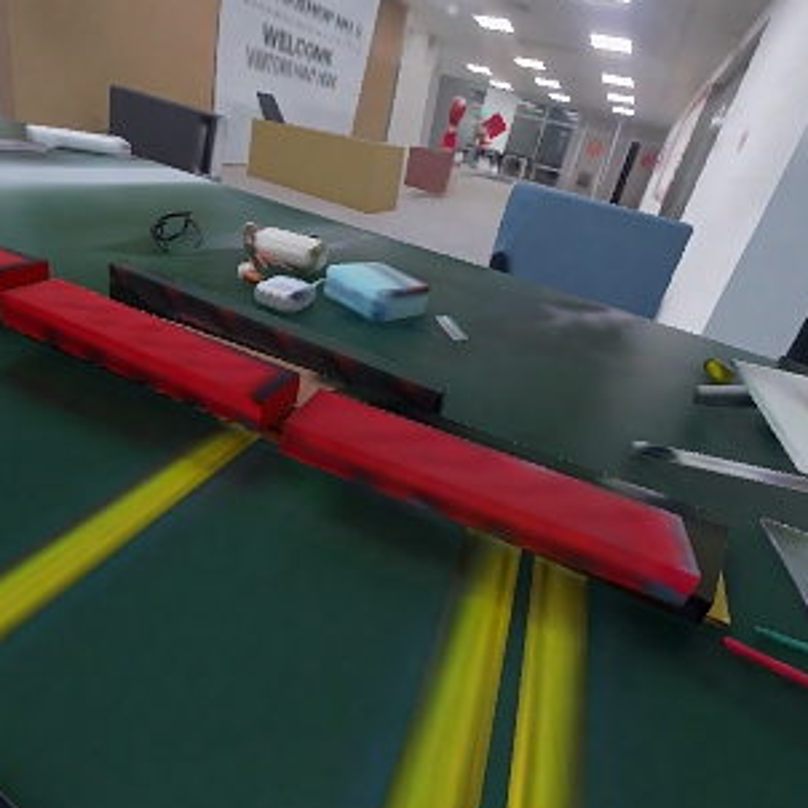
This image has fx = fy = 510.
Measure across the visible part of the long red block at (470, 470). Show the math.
Actual size ≈ 24.5 cm
Edges: (305, 402), (721, 575)
Apparent size = √((721 - 305)² + (575 - 402)²) = 451 px
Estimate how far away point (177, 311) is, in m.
0.420
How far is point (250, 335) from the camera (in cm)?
40.0
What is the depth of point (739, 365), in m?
0.391
